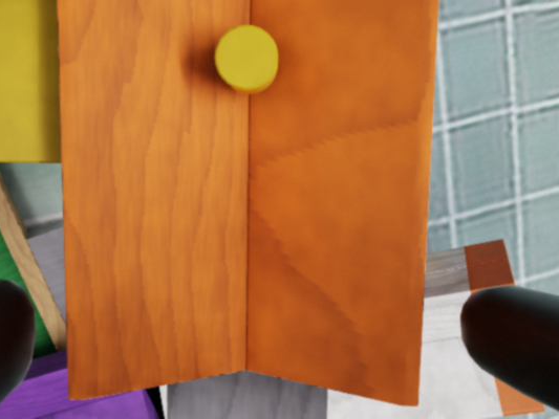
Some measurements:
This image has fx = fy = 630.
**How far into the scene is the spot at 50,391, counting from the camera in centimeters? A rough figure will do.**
roughly 26 centimetres

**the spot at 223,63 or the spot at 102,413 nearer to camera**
the spot at 223,63

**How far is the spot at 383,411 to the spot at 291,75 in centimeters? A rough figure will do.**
roughly 18 centimetres

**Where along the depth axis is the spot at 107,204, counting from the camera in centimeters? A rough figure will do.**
roughly 9 centimetres

